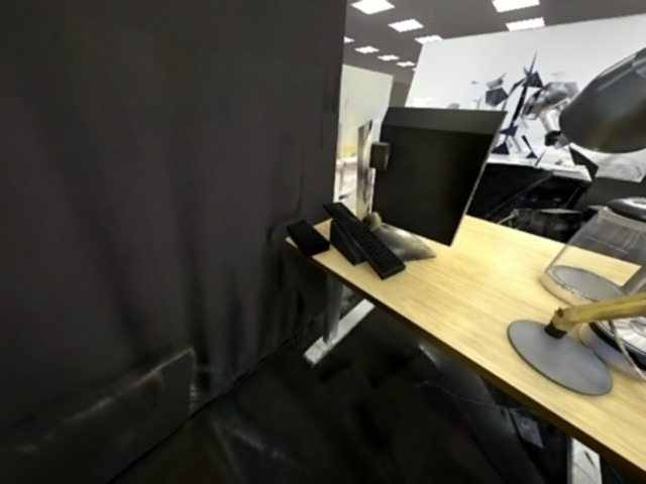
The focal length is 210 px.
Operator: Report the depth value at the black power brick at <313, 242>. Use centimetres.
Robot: The image puts the black power brick at <313, 242> at a depth of 66.3 cm.
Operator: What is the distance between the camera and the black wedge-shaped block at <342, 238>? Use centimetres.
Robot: Seen from the camera, the black wedge-shaped block at <342, 238> lies at a depth of 64.4 cm.
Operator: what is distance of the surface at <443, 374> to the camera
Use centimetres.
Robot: In this image, the depth of the surface at <443, 374> is roughly 115.0 cm.
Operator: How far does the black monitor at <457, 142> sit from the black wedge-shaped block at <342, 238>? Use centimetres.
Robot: The direct distance between the black wedge-shaped block at <342, 238> and the black monitor at <457, 142> works out to 36.3 cm.
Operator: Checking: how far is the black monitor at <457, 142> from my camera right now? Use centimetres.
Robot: Relative to the camera, the black monitor at <457, 142> sits at a depth of 48.3 cm.
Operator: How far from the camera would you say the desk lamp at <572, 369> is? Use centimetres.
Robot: The distance from the camera to the desk lamp at <572, 369> comes out to 38.1 cm.
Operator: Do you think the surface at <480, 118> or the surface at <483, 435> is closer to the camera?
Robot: When the surface at <480, 118> and the surface at <483, 435> are compared by distance to the camera, the closer is the surface at <480, 118>.
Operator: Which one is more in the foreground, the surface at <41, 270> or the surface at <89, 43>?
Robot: Weighing the surface at <41, 270> against the surface at <89, 43> for camera distance, the nearer is the surface at <89, 43>.
